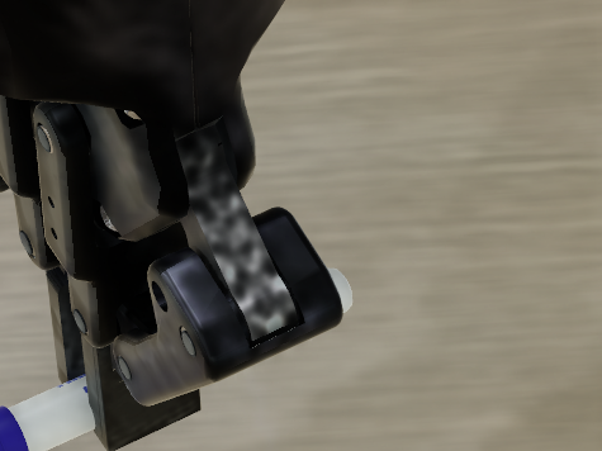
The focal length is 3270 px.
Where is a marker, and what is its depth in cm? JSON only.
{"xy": [50, 407], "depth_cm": 65.4}
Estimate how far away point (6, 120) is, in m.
0.60
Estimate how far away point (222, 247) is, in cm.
56.1
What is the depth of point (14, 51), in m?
0.53
